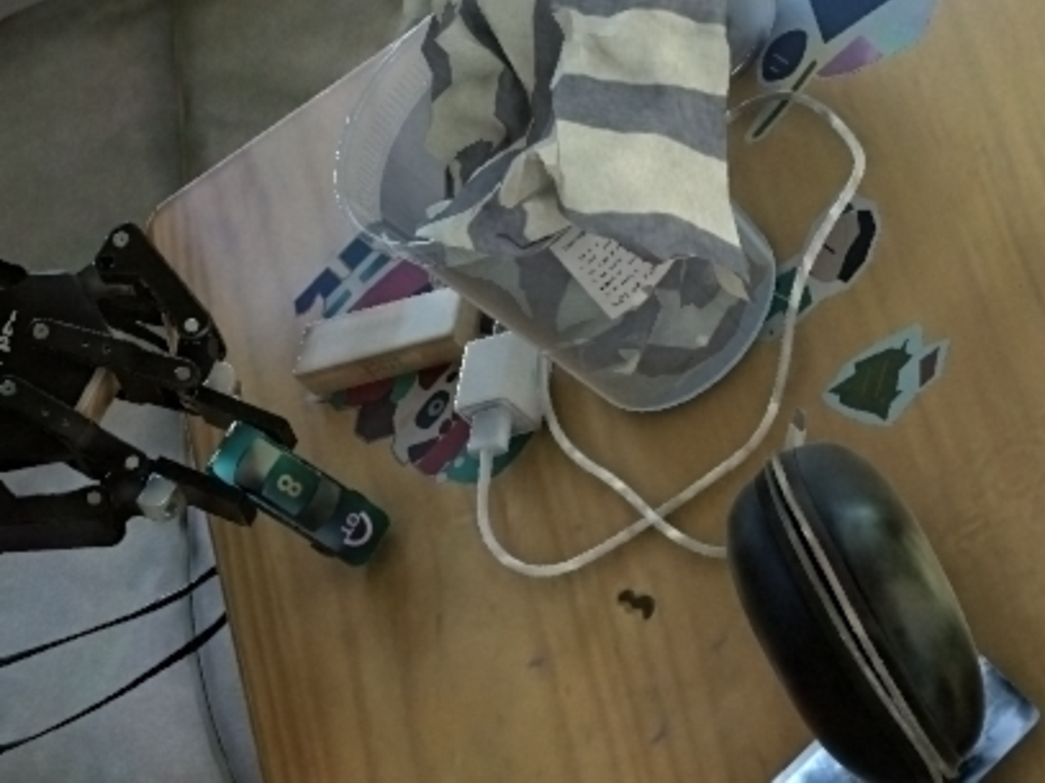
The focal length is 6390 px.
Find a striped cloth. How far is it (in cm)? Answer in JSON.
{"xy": [530, 119], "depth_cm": 228.9}
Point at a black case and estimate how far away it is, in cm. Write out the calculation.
Pixel: (820, 591)
Opposite edges: (770, 664), (947, 576)
Span in the image = √((947 - 770)² + (664 - 576)²) = 198 px
True span ≈ 6.5 cm
Depth = focal length · true span / span in the image = 6390 · 6.5 / 198 = 209.8 cm
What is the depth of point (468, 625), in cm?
232.0
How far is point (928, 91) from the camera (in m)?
2.34
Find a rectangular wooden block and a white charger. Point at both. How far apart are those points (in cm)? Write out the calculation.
Rectangular wooden block: at (437, 340), depth ≈ 239.7 cm
White charger: at (499, 412), depth ≈ 234.7 cm
Difference across the image ≈ 3.6 cm
Depth difference = 239.7 - 234.7 = 5.0 cm
Distance = √(difference across the image² + depth difference²) = √(3.6² + 5.0²) = 6.2 cm
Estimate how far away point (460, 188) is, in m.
2.29
